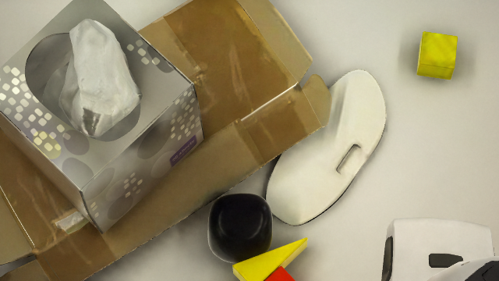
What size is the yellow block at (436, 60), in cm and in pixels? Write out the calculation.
Physical span ≈ 3.8 cm
Edges: (434, 77), (440, 33)
Span in pixels = sqrt((440 - 434)^2 + (77 - 33)^2) = 44 px
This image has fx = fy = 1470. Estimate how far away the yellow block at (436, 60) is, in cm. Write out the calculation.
Depth = focal length * physical span / span in pixels = 1470 * 3.8 / 44 = 127.0 cm
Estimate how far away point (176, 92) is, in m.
1.057
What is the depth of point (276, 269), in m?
1.176
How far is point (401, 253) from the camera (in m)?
0.893
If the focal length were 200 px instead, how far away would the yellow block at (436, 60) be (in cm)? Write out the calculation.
Depth = focal length * physical span / span in pixels = 200 * 3.8 / 44 = 17.3 cm
